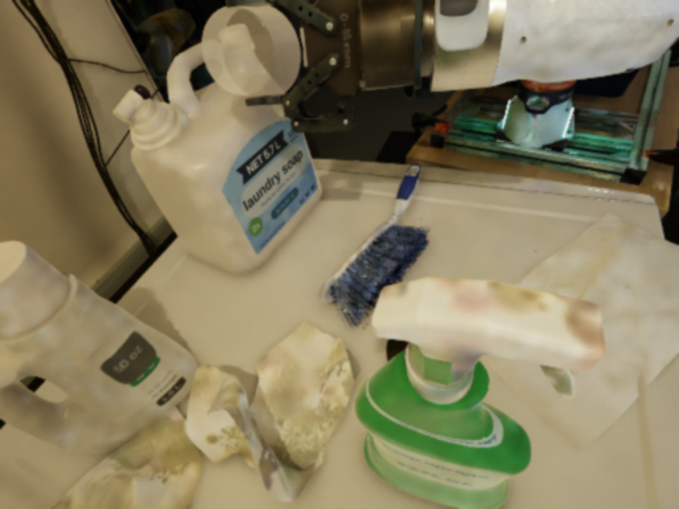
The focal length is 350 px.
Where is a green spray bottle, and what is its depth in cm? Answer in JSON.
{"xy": [410, 459], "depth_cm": 23.7}
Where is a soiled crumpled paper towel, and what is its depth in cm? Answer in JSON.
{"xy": [316, 365], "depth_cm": 39.7}
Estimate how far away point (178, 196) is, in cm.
43.8
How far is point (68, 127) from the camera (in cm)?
52.5
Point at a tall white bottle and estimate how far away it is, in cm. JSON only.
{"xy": [74, 349], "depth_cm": 28.7}
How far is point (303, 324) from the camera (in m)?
0.43
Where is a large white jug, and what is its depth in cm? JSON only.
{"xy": [243, 159], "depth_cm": 43.0}
